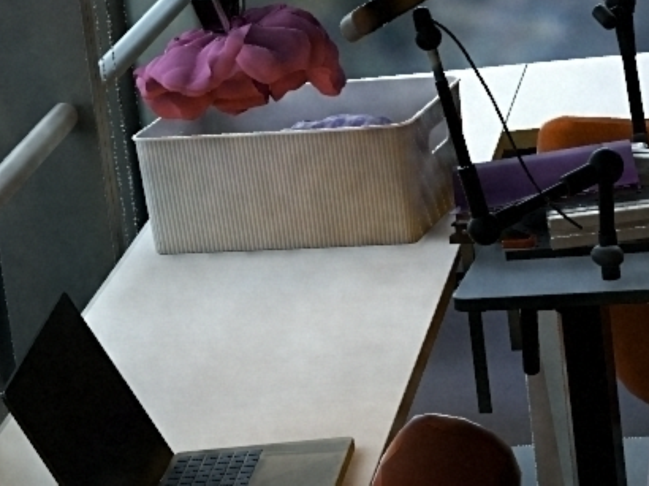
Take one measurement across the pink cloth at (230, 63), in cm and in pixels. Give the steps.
True size ~ 24.7 cm
Endpoints: (136, 82), (335, 44)
Apparent size = sqrt((335 - 136)**2 + (82 - 44)**2) = 203 px
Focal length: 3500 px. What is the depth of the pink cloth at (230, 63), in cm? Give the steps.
Depth = focal length * true size / apparent size = 3500 * 24.7 / 203 = 425.9 cm
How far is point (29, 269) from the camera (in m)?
4.771
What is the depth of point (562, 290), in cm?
413.3
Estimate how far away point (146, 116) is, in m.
5.768
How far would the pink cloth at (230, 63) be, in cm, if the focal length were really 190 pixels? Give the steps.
Depth = focal length * true size / apparent size = 190 * 24.7 / 203 = 23.1 cm
